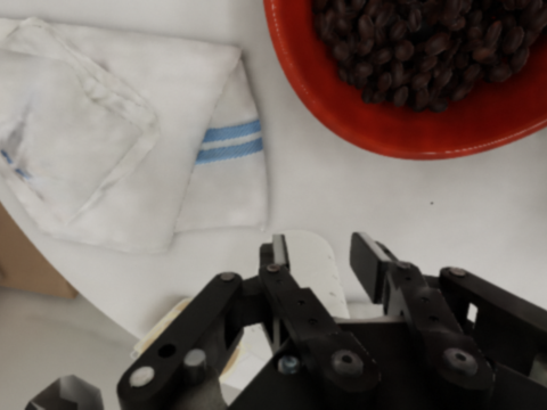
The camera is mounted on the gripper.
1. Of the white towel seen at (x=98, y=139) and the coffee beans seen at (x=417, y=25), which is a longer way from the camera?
the white towel
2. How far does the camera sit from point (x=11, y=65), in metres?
approx. 0.187 metres
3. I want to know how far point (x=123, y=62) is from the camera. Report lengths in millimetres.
approx. 184 millimetres
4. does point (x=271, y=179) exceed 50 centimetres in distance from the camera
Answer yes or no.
no
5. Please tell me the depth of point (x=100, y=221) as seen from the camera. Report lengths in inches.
approx. 10.5 inches
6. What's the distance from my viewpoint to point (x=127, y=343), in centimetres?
approx. 67.5 centimetres
